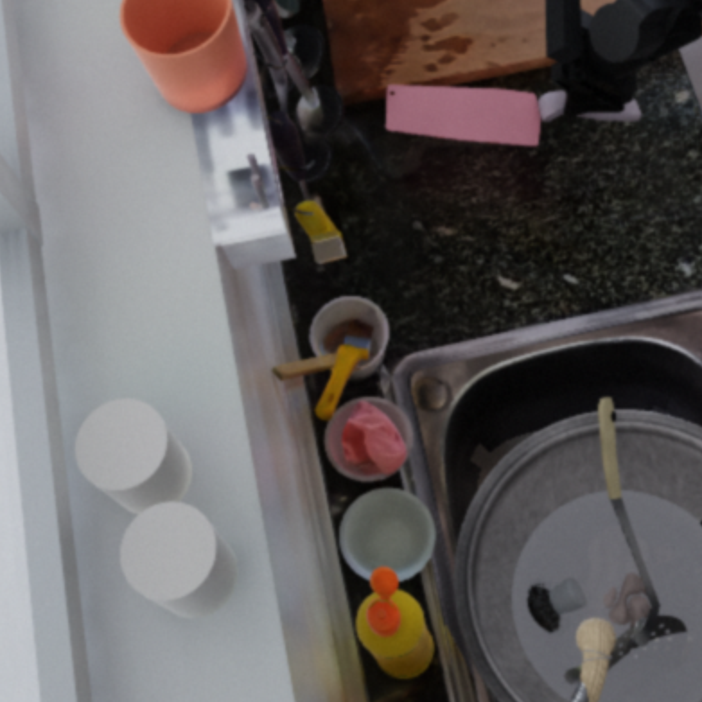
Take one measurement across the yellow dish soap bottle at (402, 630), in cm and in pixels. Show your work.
Real size ≈ 5.3 cm
Edge pixels: (368, 647), (423, 620)
Apparent size = sqrt((423 - 368)^2 + (647 - 620)^2) = 61 px
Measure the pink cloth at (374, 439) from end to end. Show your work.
Real size ≈ 6.9 cm
Edge pixels: (374, 406), (374, 473)
Apparent size = 473 - 406 = 67 px
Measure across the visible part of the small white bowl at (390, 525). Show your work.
Real size ≈ 9.8 cm
Edge pixels: (339, 535), (435, 535)
Apparent size = 435 - 339 = 96 px
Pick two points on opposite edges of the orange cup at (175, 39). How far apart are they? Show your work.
Real size ≈ 9.2 cm
Edge pixels: (133, 50), (238, 23)
Apparent size = sqrt((238 - 133)^2 + (50 - 23)^2) = 108 px
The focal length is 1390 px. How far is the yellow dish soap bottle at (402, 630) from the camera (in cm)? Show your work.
Distance from the camera = focal length * real size / apparent size = 1390 * 5.3 / 61 = 120.8 cm
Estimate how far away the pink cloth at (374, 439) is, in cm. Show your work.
Distance from the camera = focal length * real size / apparent size = 1390 * 6.9 / 67 = 143.1 cm
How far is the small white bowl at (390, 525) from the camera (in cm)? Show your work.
Distance from the camera = focal length * real size / apparent size = 1390 * 9.8 / 96 = 141.9 cm
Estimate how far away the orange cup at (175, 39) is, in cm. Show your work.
Distance from the camera = focal length * real size / apparent size = 1390 * 9.2 / 108 = 118.4 cm
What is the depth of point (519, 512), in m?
1.491
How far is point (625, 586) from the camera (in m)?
1.484
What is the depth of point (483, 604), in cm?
142.4
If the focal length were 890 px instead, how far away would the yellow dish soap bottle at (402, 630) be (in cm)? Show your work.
Distance from the camera = focal length * real size / apparent size = 890 * 5.3 / 61 = 77.3 cm
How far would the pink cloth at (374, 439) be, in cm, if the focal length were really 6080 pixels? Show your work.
Distance from the camera = focal length * real size / apparent size = 6080 * 6.9 / 67 = 626.1 cm
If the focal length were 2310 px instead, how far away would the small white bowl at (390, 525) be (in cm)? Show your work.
Distance from the camera = focal length * real size / apparent size = 2310 * 9.8 / 96 = 235.8 cm
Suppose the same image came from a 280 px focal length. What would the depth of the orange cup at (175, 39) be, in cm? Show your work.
Distance from the camera = focal length * real size / apparent size = 280 * 9.2 / 108 = 23.9 cm
